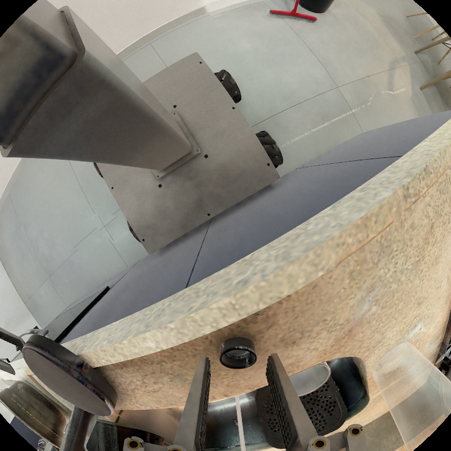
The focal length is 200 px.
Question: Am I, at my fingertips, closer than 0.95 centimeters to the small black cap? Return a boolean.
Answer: false

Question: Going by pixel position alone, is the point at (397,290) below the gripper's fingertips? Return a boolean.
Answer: False.

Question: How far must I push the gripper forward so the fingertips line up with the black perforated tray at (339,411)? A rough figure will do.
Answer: The black perforated tray at (339,411) is 10 centimeters ahead.

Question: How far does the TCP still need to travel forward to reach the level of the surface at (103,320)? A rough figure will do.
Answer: 21 centimeters forward.

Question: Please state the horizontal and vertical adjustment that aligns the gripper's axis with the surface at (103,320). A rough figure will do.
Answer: The in-plane displacement from the gripper axis to the surface at (103,320) amounts to 27 centimeters left and 10 centimeters down.

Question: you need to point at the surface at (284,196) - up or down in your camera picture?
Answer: Up in the wrist-cam view.

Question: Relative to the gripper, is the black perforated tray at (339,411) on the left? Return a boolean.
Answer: false

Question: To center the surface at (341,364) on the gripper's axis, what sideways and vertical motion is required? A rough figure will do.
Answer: The alignment correction needed for the surface at (341,364) in the end effector's frame is 25 centimeters right and 21 centimeters down.

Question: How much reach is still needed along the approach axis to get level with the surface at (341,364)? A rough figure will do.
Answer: About 19 centimeters.

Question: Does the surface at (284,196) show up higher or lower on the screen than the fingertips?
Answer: In the image, the surface at (284,196) appears higher than the fingertips.

